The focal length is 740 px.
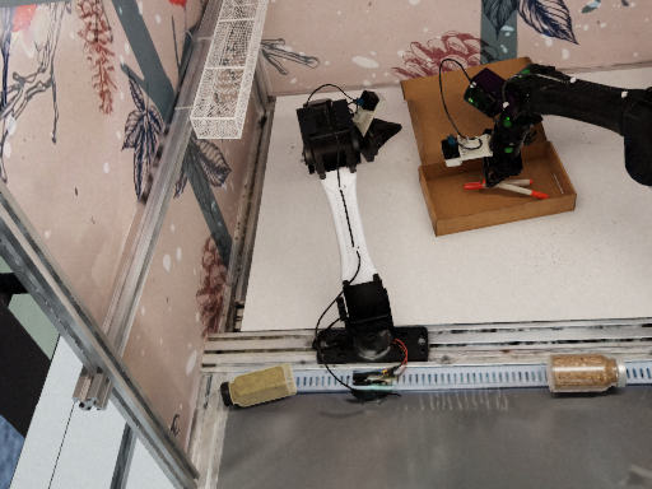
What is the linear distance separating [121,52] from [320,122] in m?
0.352

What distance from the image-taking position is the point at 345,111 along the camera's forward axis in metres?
1.265

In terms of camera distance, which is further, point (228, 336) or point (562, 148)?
point (562, 148)

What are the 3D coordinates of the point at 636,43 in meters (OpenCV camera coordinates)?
(0.733, -0.474, 1.749)

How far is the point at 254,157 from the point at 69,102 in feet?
2.907

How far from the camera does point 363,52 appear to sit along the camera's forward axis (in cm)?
180.8

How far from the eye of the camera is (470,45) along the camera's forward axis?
5.822 feet

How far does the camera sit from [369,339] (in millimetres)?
1273

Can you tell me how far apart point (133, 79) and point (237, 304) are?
0.522 metres

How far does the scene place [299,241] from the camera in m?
1.539

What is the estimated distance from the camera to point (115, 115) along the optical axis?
1069mm

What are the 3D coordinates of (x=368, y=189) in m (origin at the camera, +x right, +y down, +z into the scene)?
(0.093, -0.120, 1.607)

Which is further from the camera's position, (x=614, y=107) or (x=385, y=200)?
(x=385, y=200)

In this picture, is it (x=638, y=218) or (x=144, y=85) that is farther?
(x=638, y=218)

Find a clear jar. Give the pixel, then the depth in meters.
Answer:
(269, 377), 1.277 meters

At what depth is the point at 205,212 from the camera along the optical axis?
4.775 ft

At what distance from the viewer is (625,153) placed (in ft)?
3.698

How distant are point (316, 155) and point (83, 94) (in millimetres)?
401
